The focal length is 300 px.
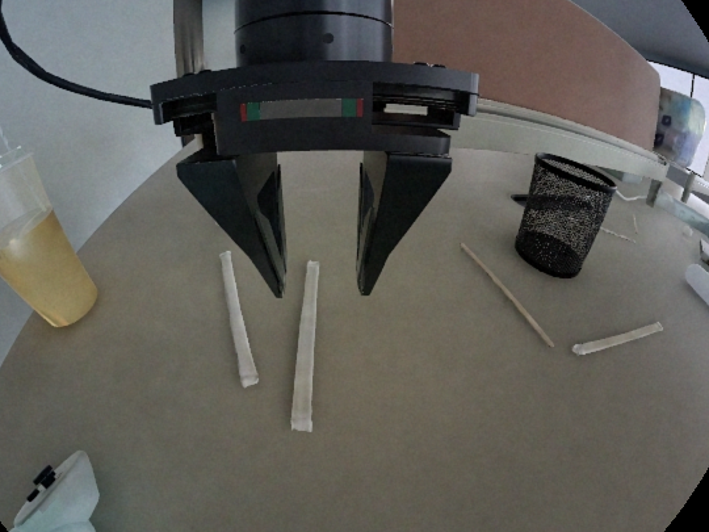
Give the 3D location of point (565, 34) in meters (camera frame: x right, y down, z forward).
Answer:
(0.293, -0.305, 0.239)

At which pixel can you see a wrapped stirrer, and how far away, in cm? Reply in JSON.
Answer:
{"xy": [242, 350], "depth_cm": 16.7}

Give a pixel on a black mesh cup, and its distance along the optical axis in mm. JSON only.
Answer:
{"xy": [561, 174], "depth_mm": 197}

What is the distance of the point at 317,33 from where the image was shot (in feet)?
0.205

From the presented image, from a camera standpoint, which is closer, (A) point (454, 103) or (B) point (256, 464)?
(A) point (454, 103)

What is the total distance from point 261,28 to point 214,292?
19.2 cm

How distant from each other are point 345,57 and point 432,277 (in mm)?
194

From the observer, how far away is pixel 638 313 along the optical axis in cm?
19.7

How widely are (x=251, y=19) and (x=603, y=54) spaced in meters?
0.532

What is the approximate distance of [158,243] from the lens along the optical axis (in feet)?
0.866

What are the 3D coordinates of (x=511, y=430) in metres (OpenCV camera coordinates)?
(0.087, 0.090, 0.129)

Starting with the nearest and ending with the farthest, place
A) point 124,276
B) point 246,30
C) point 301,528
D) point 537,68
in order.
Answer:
point 246,30 → point 301,528 → point 124,276 → point 537,68

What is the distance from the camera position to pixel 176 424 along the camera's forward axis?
4.81 inches

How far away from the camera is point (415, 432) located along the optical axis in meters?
0.133

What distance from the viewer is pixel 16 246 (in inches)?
4.13

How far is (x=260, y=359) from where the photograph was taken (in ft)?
0.544

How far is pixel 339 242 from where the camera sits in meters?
0.277

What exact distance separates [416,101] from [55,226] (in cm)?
25.9

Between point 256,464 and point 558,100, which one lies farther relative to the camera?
point 558,100
